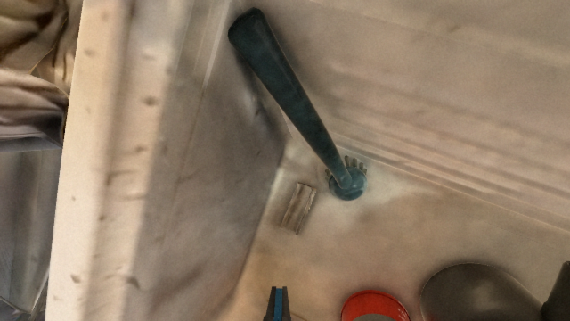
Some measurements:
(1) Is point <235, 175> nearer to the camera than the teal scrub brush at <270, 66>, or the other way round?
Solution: The teal scrub brush at <270, 66>
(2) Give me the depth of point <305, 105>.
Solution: Roughly 193 millimeters
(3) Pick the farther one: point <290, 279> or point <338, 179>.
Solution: Point <290, 279>
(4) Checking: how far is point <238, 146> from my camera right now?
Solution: Roughly 213 millimeters
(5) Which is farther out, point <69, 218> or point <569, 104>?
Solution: Point <69, 218>
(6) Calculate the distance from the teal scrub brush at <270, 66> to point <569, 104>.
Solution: Roughly 159 millimeters
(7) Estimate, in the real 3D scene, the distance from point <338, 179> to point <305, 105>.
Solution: Roughly 131 millimeters
